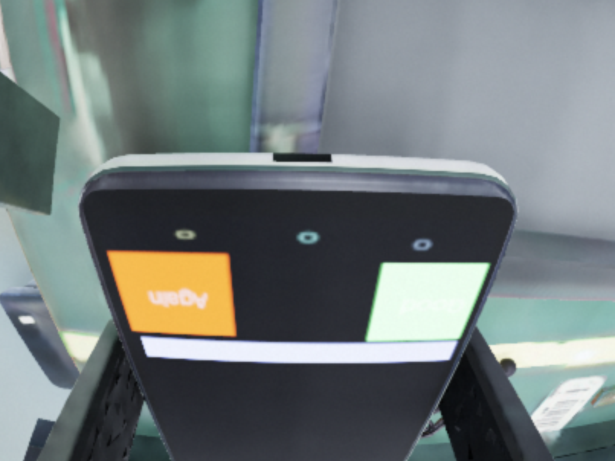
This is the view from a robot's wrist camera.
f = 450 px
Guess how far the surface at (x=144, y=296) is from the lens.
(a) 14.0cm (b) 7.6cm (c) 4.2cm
b
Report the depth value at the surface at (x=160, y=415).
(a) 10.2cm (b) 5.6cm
a
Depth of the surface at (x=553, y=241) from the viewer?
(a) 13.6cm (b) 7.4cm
a
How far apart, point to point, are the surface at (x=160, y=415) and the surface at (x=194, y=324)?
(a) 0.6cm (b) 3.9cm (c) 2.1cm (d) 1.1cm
b
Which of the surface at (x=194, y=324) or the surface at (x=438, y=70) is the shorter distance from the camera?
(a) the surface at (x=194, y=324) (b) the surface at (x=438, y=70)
a
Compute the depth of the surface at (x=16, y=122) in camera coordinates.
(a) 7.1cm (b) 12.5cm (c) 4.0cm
a
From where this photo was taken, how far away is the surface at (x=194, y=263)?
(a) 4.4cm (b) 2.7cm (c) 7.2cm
c
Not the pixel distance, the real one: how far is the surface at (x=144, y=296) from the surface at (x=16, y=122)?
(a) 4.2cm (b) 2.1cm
a
